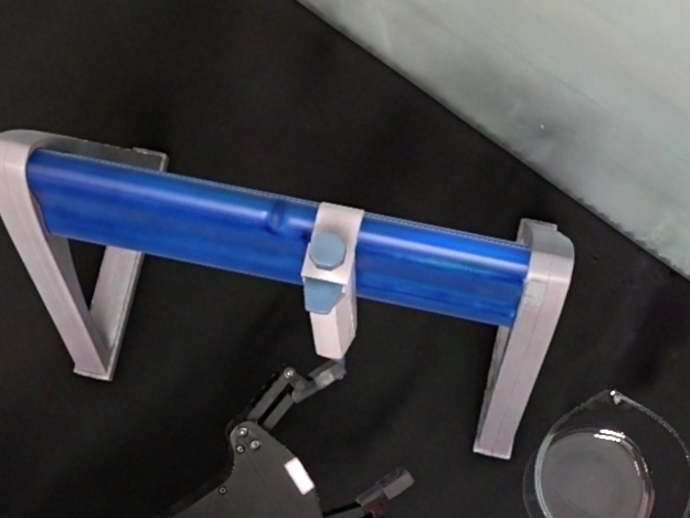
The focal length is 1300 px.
Input: is the clear glass beaker seen at x=581, y=496 further away than 57cm from cam
Reply YES or NO.
Output: YES.
Input: What distance separates the clear glass beaker seen at x=581, y=496 from the point at x=526, y=445? Give it in cm.
Output: Estimated: 5.3cm.
Input: From where this photo was taken, how far away is the point at x=621, y=33? Give it in cm.
Output: About 66.1cm from the camera.
Input: Can you see whether the point at x=29, y=215 or the point at x=151, y=377 is farther from the camera?
Output: The point at x=151, y=377 is deeper.
Input: Give the depth of the point at x=430, y=291 relative to the camera. Give it in cm.
Output: That's 68.0cm.
Input: what depth is the point at x=526, y=445 at
Give it in cm.
Output: That's 88.8cm.
Input: Which is at less depth: the point at x=237, y=66 or the point at x=509, y=344?
Output: The point at x=509, y=344 is nearer.
Input: Kindly provide the distance between the point at x=621, y=33 and the point at x=430, y=291. Give it in cm.
Output: About 16.3cm.
